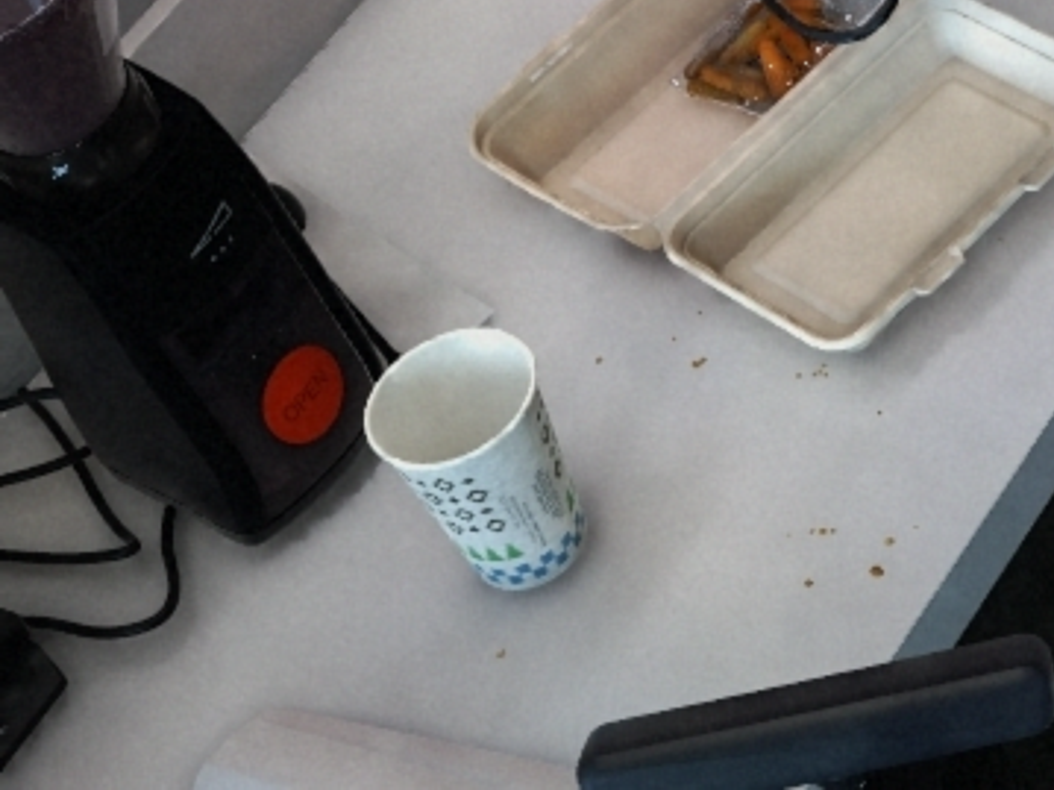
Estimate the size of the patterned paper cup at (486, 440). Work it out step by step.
Actual span ~ 13.2 cm
Opposite edges: (411, 350), (579, 551)
Span in the image = sqrt((579 - 411)**2 + (551 - 350)**2) = 262 px
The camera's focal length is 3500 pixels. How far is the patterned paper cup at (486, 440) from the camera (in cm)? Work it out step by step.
Distance from the camera = focal length * actual span / span in the image = 3500 * 13.2 / 262 = 176.3 cm
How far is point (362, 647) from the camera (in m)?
1.753
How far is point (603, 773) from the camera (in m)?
1.234
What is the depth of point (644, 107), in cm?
197.8
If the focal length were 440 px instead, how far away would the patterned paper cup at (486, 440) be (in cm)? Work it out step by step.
Distance from the camera = focal length * actual span / span in the image = 440 * 13.2 / 262 = 22.2 cm
